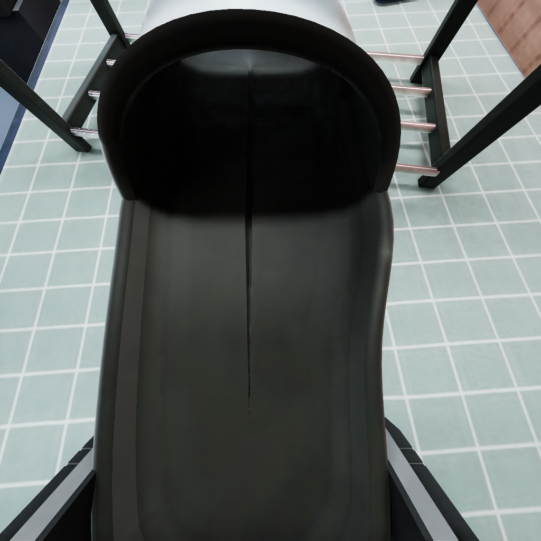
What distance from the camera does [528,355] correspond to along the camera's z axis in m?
0.16

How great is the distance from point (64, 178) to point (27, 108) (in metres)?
0.06

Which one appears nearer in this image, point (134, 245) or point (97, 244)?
point (134, 245)

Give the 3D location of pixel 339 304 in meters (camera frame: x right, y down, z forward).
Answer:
(0.025, 0.012, 0.066)

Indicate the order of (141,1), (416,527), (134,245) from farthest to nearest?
(141,1) > (134,245) > (416,527)

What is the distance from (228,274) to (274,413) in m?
0.05

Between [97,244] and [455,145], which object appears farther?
[97,244]

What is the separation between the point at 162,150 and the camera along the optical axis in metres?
0.08

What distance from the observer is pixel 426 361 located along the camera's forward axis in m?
0.16

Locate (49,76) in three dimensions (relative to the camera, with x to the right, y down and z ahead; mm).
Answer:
(-319, -280, 261)

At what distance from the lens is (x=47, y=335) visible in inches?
6.57

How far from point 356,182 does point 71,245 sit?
272 mm

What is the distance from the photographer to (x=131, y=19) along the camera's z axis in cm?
29.6

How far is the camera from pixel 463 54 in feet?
0.88

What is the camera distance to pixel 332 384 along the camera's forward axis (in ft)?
0.20

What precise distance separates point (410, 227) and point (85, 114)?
39.9 cm

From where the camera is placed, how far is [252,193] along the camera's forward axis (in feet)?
0.27
